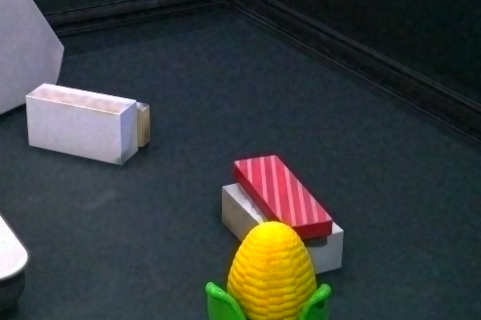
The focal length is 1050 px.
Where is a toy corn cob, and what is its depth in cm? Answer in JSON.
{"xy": [274, 262], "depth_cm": 43.4}
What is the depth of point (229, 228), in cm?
58.5
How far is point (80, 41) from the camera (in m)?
0.867
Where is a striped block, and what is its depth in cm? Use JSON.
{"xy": [280, 194], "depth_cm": 55.2}
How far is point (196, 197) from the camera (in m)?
0.621
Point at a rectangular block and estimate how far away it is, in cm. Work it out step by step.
Pixel: (144, 128)
Edges: (143, 103), (144, 146)
Size in pixels = √((144 − 143)² + (146 − 103)²) = 43 px
Actual size ≈ 2.8 cm
Depth = focal length × actual size ÷ size in pixels = 1050 × 2.8 ÷ 43 = 68.4 cm
